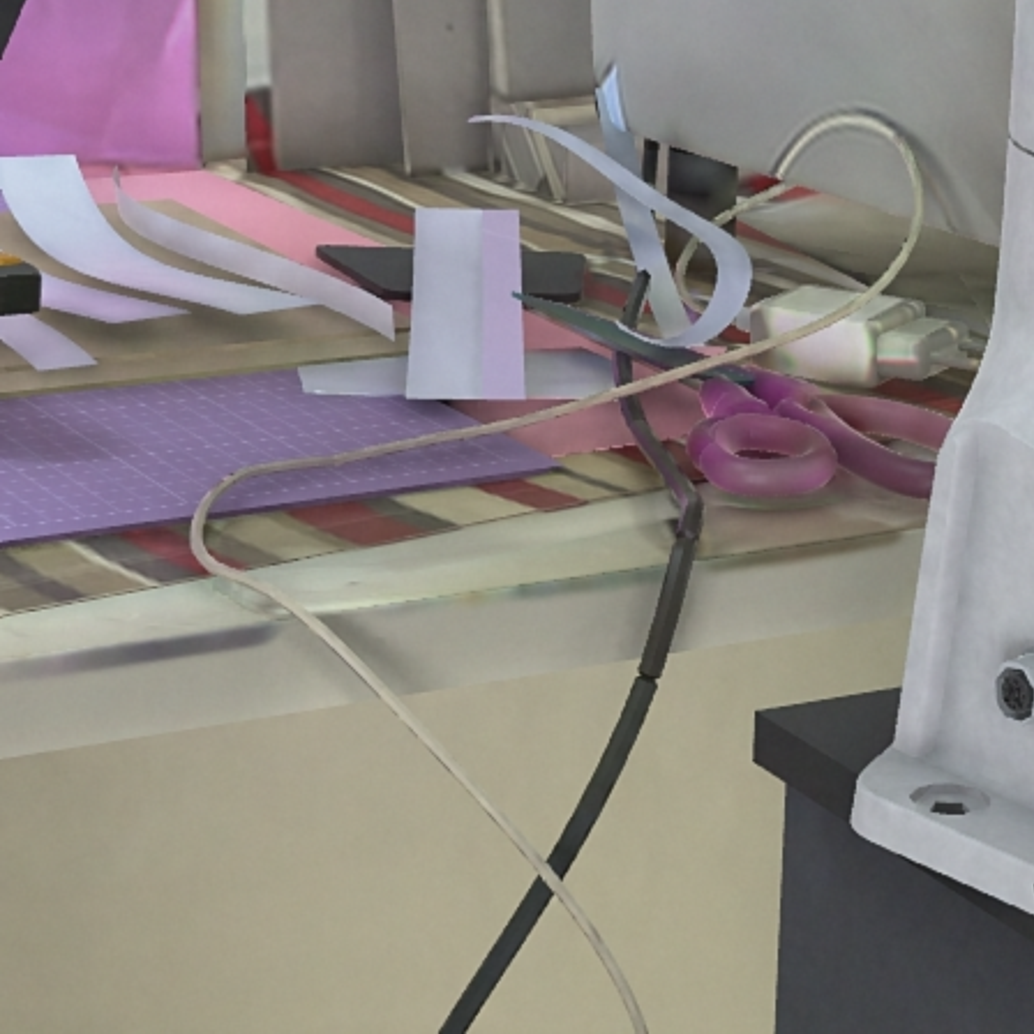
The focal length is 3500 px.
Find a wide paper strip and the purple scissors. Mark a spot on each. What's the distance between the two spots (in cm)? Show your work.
Wide paper strip: at (465, 351), depth ≈ 109.9 cm
Purple scissors: at (802, 418), depth ≈ 103.6 cm
Gap across the image ≈ 10.6 cm
Depth gap = 109.9 − 103.6 = 6.3 cm
Straight-line distance = √(gap across the image² + depth gap²) = √(10.6² + 6.3²) = 12.3 cm
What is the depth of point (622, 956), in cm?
164.4
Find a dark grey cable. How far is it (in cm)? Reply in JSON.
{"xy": [688, 520], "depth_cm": 93.2}
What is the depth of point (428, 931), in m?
1.58
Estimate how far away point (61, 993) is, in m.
1.49
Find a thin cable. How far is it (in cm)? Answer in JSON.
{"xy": [490, 806], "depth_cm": 88.3}
